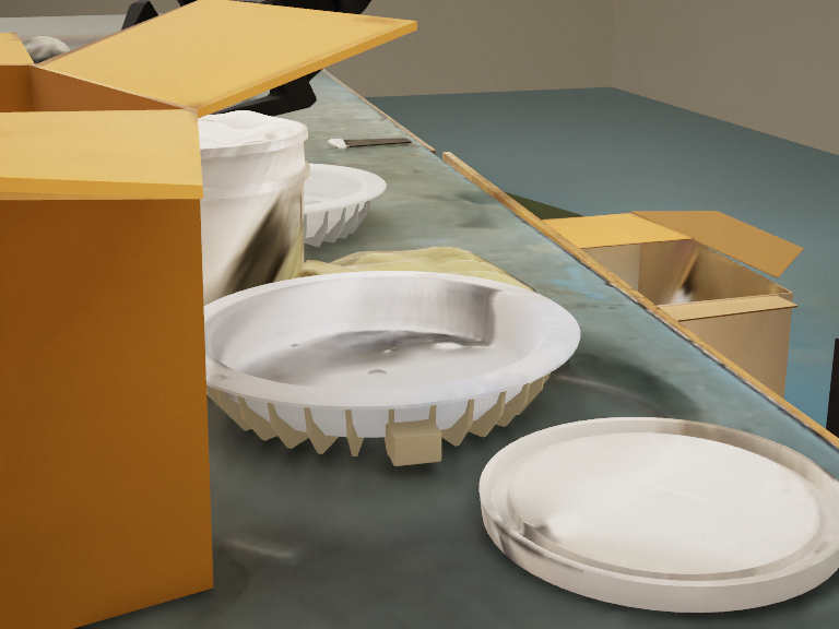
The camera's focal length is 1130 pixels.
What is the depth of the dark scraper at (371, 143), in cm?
110.1
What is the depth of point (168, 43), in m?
0.377
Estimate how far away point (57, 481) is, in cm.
30.3
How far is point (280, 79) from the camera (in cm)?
30.6
